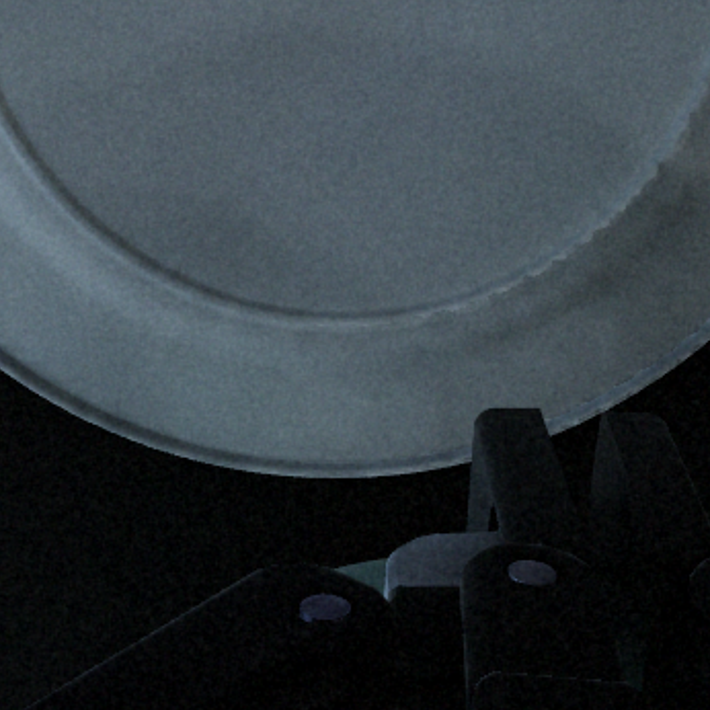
**how far away is point 446,288 from point 665,403
(A) 52 mm
(B) 78 mm**
(A)

**So how far away from us is point 154,150 in this picture?
(A) 243 mm
(B) 149 mm**
(A)

**What's the depth to point 296,323?
(A) 73 mm
(B) 471 mm
(C) 136 mm
(D) 253 mm**
(D)

**Distance from point 296,323 to point 647,335?
(A) 122 mm
(B) 64 mm
(C) 232 mm**
(B)

**quick q: point 446,288 under 100 mm from the cam?
(A) Yes
(B) No**
(B)

